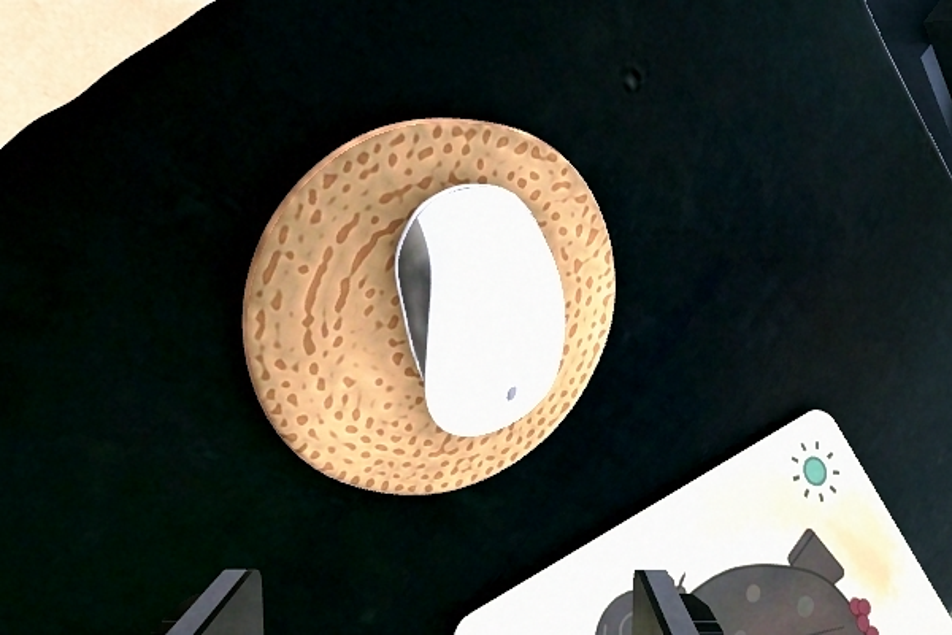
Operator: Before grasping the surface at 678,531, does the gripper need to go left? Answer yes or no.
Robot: No.
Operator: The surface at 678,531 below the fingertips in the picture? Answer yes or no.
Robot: No.
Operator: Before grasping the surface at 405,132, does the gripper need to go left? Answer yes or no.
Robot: Yes.
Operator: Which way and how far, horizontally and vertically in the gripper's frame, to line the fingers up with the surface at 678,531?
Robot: Right 10.7 cm, down 6.9 cm.
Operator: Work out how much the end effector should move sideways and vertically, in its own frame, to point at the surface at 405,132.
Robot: Left 2.2 cm, up 12.3 cm.
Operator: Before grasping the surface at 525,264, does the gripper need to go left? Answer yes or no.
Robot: No.
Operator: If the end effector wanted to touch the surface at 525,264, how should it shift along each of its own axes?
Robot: Right 2.0 cm, up 7.7 cm, forward 7.8 cm.
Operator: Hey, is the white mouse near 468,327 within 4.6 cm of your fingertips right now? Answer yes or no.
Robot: No.
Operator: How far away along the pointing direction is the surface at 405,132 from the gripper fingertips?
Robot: 8.0 cm.
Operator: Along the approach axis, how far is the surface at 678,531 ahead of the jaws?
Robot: 18.8 cm.
